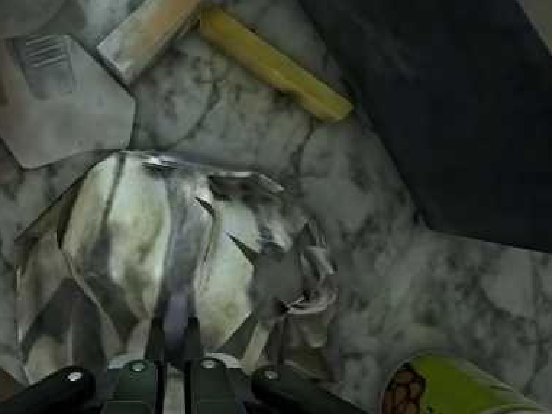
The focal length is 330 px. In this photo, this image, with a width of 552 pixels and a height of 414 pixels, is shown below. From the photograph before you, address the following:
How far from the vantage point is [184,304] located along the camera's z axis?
139 millimetres

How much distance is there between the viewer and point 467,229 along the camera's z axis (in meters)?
0.254

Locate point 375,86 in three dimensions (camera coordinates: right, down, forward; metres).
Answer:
(0.054, -0.084, 0.238)

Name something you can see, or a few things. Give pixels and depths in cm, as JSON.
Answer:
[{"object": "flat whitish packaging", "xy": [54, 74], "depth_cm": 17.6}, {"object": "wooden block", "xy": [148, 45], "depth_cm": 18.1}]

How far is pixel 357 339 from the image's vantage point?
0.911 feet

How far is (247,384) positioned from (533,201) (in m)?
0.163

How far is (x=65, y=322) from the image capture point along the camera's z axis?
18.4cm

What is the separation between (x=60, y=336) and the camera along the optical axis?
0.183 meters

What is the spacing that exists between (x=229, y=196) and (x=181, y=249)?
8.4 centimetres

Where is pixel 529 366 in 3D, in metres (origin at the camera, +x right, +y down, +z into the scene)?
(0.156, 0.104, 0.320)

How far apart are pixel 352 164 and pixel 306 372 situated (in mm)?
147

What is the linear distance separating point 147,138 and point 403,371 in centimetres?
24.0

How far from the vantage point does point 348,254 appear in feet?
0.888

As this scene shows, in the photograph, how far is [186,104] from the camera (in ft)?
0.727

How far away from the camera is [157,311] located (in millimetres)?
146
